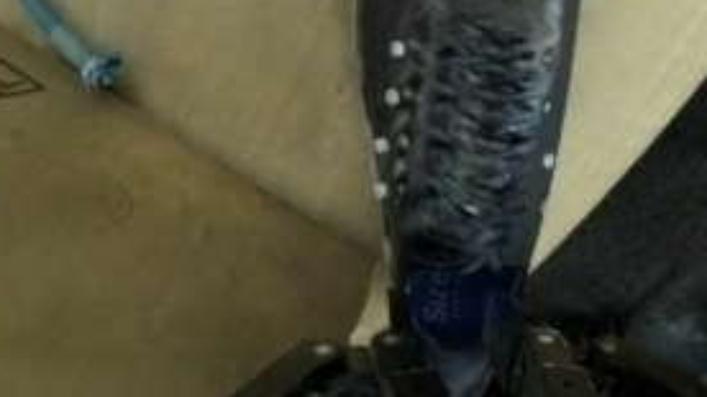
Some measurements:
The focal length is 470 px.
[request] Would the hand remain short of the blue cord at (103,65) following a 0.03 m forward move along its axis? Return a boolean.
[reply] true
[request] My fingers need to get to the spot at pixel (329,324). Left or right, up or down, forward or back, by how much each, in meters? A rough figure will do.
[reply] 0.04 m left, 0.01 m down, 0.02 m forward
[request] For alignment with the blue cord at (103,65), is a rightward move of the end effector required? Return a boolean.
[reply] false
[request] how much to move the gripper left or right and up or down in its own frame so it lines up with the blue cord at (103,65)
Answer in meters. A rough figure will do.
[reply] 0.16 m left, 0.10 m up
